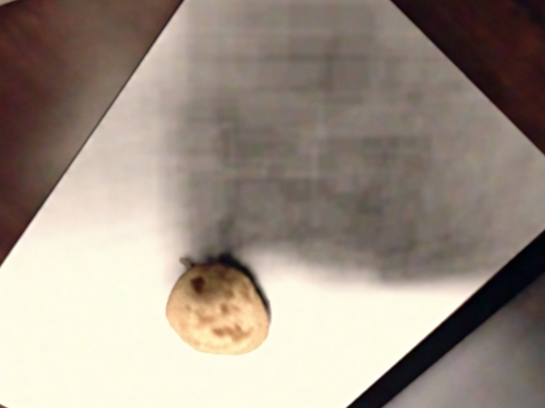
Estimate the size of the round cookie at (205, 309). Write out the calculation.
Actual size ≈ 3.8 cm
Opposite edges: (165, 309), (266, 309)
Size in the image = 266 - 165 = 101 px
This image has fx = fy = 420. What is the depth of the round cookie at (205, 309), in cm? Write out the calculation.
Depth = focal length * actual size / size in the image = 420 * 3.8 / 101 = 15.8 cm
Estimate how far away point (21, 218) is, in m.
0.152
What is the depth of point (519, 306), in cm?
14.8
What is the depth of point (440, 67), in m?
0.134
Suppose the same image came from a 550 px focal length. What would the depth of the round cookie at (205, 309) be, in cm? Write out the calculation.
Depth = focal length * actual size / size in the image = 550 * 3.8 / 101 = 20.7 cm
